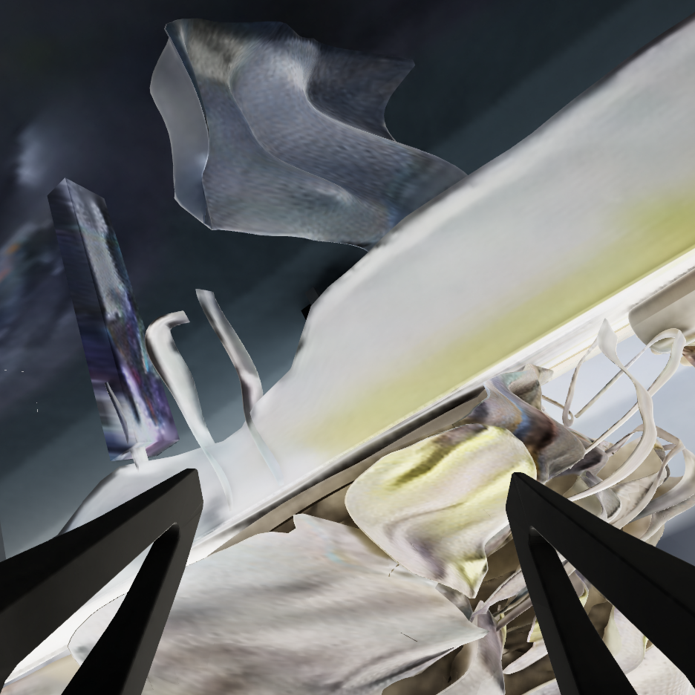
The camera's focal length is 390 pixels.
camera-nearest of the crumpled bag at x=300, y=119 and the spot at pixel x=125, y=641 ... The spot at pixel x=125, y=641
the spot at pixel x=552, y=513 camera range ... 0.087 m
the crumpled bag at x=300, y=119 to the spot at pixel x=686, y=292 dist ... 0.424 m
camera range to the spot at pixel x=402, y=647 ... 0.289 m
farther-by the spot at pixel x=686, y=292 vs the spot at pixel x=485, y=571 ... 0.064 m
sensor-to-spot at pixel x=592, y=694 distance ... 0.078 m
